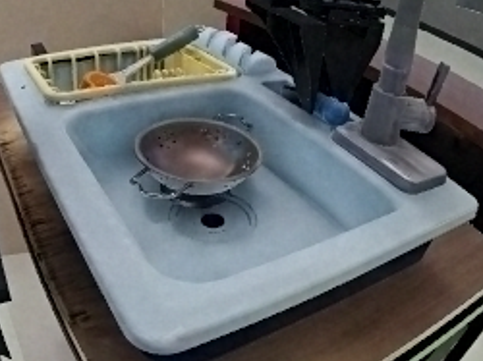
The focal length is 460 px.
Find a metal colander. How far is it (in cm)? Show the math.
Pixel: (192, 165)
Edge pixels: (139, 161), (262, 161)
Size in pixels = 262 - 139 = 123 px
Real size: about 9.2 cm
Depth = focal length * real size / size in pixels = 460 * 9.2 / 123 = 34.4 cm
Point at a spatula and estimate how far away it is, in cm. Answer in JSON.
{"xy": [192, 31], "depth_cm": 44.9}
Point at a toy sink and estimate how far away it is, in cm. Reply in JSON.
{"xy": [315, 234], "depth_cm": 33.7}
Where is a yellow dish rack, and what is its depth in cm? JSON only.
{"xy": [205, 68], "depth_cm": 41.5}
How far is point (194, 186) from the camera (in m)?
0.32
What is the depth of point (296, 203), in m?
0.37
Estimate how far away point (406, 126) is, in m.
0.31
